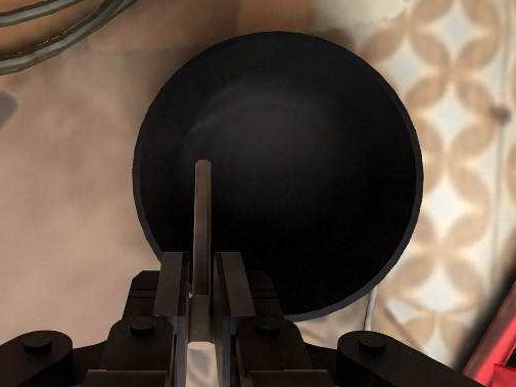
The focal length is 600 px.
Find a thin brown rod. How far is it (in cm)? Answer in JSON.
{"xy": [195, 339], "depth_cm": 15.2}
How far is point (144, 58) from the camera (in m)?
0.257
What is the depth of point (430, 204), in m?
0.249
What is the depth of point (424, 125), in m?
0.252
